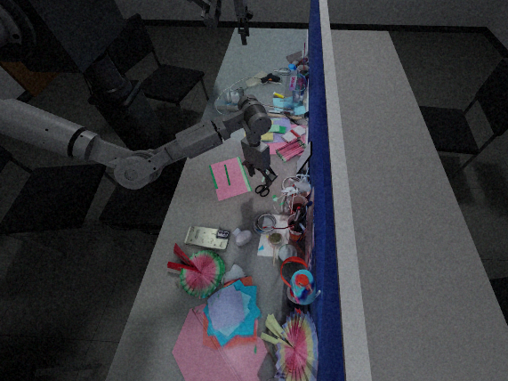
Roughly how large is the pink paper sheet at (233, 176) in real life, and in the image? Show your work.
Physical size ≈ 14.8 cm
Endpoints: (213, 183), (245, 173)
Apparent size = √((245 − 213)² + (183 − 173)²) = 34 px
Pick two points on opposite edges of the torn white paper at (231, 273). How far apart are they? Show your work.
Physical size ≈ 7.5 cm
Endpoints: (221, 279), (241, 269)
Apparent size = √((241 − 221)² + (279 − 269)²) = 22 px
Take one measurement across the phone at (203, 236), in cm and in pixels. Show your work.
Physical size ≈ 16.3 cm
Endpoints: (186, 234), (228, 240)
Apparent size = √((228 − 186)² + (240 − 234)²) = 42 px
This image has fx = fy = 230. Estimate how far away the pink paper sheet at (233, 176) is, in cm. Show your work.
Depth = focal length × physical size / apparent size = 230 × 14.8 / 34 = 100.1 cm
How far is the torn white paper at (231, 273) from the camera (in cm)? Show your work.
Depth = focal length × physical size / apparent size = 230 × 7.5 / 22 = 78.4 cm
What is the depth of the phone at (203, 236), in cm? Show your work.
Depth = focal length × physical size / apparent size = 230 × 16.3 / 42 = 89.3 cm
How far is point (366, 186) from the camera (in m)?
1.027
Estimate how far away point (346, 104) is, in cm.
133.5
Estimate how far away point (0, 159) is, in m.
1.270
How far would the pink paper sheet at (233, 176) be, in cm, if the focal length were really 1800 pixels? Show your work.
Depth = focal length × physical size / apparent size = 1800 × 14.8 / 34 = 783.5 cm
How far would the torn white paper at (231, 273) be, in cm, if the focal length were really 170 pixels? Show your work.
Depth = focal length × physical size / apparent size = 170 × 7.5 / 22 = 58.0 cm
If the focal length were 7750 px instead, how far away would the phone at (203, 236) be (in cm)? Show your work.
Depth = focal length × physical size / apparent size = 7750 × 16.3 / 42 = 3007.7 cm
